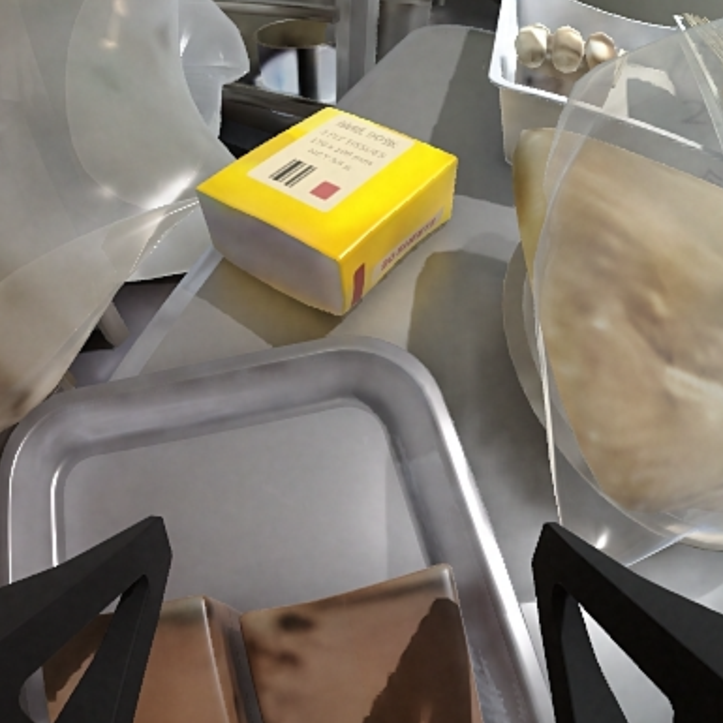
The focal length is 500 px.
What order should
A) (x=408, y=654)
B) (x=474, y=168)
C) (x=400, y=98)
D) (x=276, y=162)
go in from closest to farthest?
1. (x=408, y=654)
2. (x=276, y=162)
3. (x=474, y=168)
4. (x=400, y=98)

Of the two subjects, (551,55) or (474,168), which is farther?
(474,168)

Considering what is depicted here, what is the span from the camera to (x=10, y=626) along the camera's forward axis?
0.051 meters

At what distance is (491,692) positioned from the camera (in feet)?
0.468

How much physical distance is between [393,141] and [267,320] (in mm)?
117

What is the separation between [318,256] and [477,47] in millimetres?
406

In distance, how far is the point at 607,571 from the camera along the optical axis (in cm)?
7.6

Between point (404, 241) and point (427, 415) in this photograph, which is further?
point (404, 241)

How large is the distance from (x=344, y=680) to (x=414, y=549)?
6.7 centimetres

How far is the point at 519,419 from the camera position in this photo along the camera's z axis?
21.5 centimetres

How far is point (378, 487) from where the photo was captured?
0.621 ft

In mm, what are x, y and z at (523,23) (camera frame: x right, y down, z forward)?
(201, -418, 492)

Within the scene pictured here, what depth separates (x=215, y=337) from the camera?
0.765ft

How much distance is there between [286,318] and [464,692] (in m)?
0.182

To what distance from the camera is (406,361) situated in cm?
19.6

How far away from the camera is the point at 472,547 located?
15.9 cm

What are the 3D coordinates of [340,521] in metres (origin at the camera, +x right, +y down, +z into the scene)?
(-0.008, 0.061, 0.181)

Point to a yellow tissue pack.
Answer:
(288, 218)
